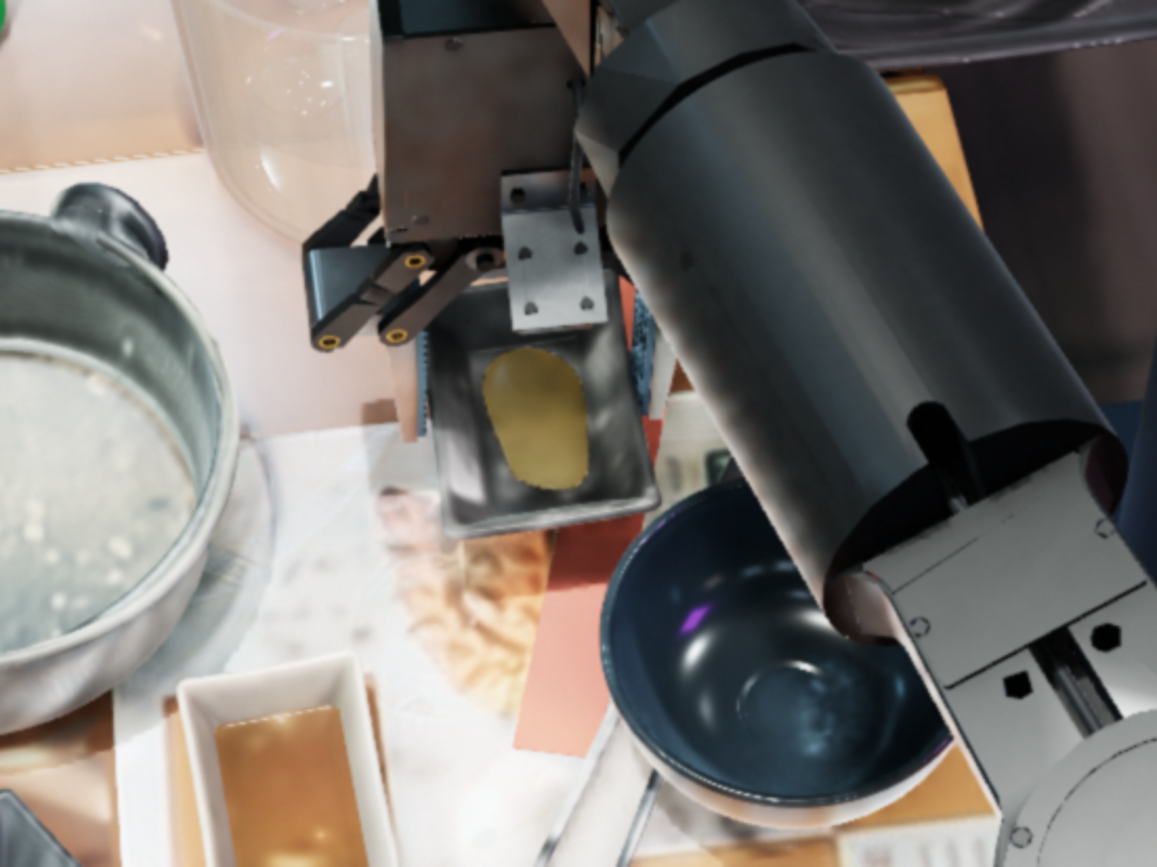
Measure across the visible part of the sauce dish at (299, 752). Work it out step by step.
Real size: about 5.5 cm
Opposite edges: (195, 790), (377, 757)
Size in pixels = sqrt((377 - 195)^2 + (790 - 757)^2) = 185 px
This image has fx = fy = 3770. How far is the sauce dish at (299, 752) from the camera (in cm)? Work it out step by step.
Distance = focal length * real size / size in pixels = 3770 * 5.5 / 185 = 112.1 cm
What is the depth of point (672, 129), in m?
0.76
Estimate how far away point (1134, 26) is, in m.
1.31
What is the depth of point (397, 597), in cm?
119.2
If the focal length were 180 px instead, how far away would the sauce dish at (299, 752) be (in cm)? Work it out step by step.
Distance = focal length * real size / size in pixels = 180 * 5.5 / 185 = 5.4 cm
